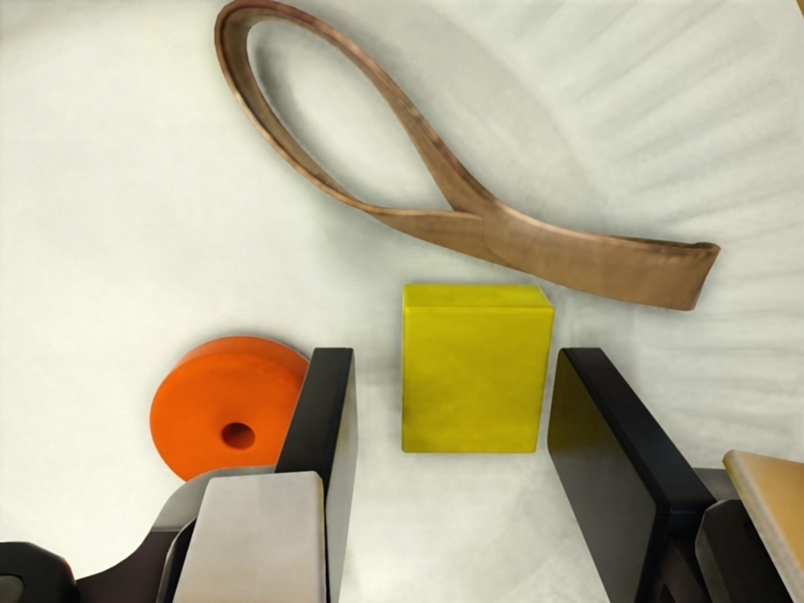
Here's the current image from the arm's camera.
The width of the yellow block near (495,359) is 2.7 cm.
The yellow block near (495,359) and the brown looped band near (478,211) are 2.9 cm apart.
